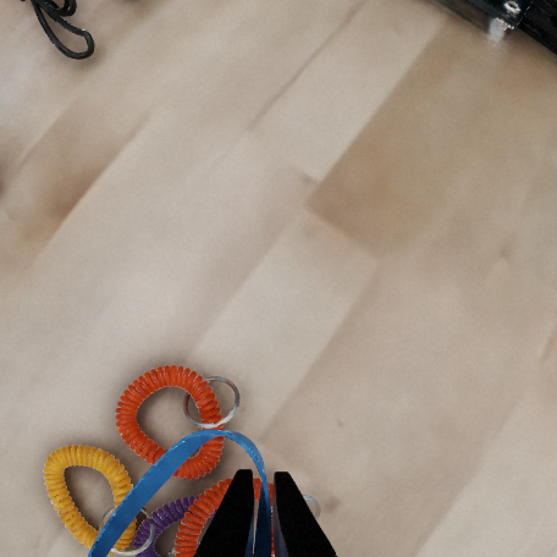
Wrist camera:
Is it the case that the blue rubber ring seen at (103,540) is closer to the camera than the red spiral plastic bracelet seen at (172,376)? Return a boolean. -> true
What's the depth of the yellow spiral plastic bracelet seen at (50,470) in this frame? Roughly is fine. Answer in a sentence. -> It's roughly 19 cm from the lens.
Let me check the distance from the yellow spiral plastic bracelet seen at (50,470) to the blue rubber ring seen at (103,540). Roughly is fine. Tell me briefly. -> Close to 9 cm.
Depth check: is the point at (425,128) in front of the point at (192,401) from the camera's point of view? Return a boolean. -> false
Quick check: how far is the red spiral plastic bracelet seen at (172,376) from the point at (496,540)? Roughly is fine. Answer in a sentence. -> That's roughly 17 cm.
